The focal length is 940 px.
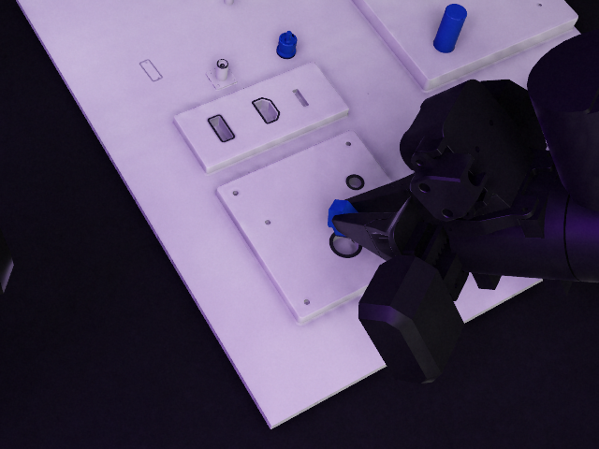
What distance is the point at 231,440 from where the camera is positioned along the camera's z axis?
0.552 metres

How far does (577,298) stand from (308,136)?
216 mm

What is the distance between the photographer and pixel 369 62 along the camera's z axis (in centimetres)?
70.7

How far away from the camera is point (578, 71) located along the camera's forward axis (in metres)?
0.406

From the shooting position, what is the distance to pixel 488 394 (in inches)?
23.11

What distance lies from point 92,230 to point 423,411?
24.1cm

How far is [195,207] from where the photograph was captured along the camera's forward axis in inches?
24.51

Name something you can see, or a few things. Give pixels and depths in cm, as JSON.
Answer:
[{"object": "blue peg", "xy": [454, 28], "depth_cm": 68.0}]

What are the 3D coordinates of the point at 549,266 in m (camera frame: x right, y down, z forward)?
(0.126, 0.021, 0.472)

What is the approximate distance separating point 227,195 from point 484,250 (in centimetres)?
19.7

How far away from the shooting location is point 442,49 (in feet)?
2.297

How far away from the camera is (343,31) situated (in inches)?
28.34

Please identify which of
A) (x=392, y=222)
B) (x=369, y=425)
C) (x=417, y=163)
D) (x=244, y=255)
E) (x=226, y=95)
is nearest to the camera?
(x=417, y=163)

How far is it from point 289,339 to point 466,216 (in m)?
0.165

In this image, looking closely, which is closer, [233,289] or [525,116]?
[525,116]

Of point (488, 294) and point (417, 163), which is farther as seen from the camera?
point (488, 294)

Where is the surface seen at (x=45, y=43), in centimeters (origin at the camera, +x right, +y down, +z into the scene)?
(-18.4, -13.1, 67.8)

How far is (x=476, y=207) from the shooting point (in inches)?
18.18
